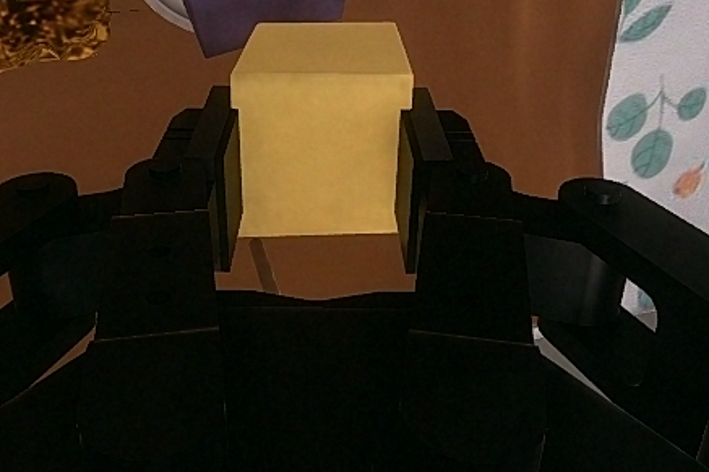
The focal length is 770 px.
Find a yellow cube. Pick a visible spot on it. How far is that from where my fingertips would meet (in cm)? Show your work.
Where the fingertips would meet: pixel (319, 142), depth ≈ 15.6 cm
Yellow cube: pixel (309, 135), depth ≈ 14.5 cm
Forward = object depth - fingertip depth = 14.5 - 15.6 = -1.1 cm
Right of the fingertips ≈ -0.2 cm
Down from the fingertips ≈ -0.1 cm
Total distance = √(forward² + right² + down²) = √((-1.1)² + (-0.2)² + (-0.1)²) = 1.1 cm
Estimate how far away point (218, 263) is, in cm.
13.3
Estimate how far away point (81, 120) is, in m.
0.26
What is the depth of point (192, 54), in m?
0.30
